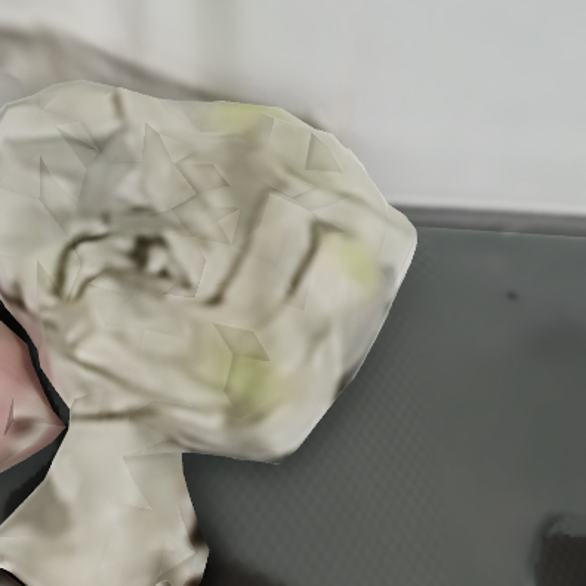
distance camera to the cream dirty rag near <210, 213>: 5 inches.
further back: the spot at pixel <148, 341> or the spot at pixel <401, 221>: The spot at pixel <401, 221>.
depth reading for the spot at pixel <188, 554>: 4 inches.
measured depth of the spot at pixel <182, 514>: 4 inches.
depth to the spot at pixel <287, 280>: 5 inches.
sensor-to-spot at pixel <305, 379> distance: 5 inches.
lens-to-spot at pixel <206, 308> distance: 5 inches.
